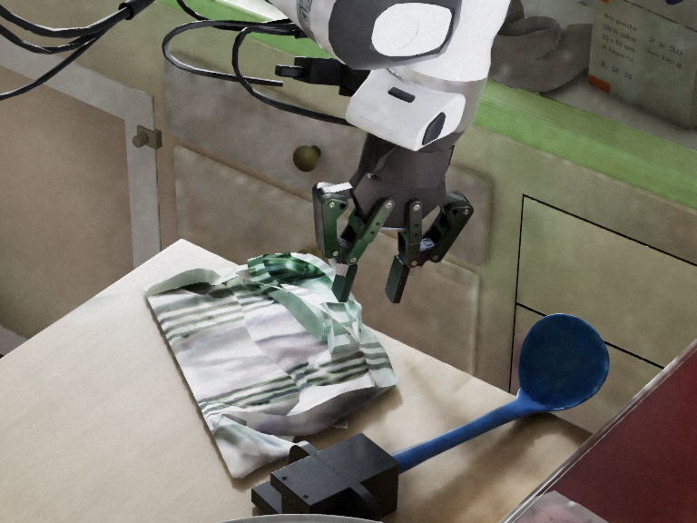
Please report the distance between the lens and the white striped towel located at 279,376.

1.61 m

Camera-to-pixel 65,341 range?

1.65 m

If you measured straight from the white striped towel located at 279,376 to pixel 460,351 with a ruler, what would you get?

0.67 m

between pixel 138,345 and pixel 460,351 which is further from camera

pixel 460,351

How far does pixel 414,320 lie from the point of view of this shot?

2.27 m

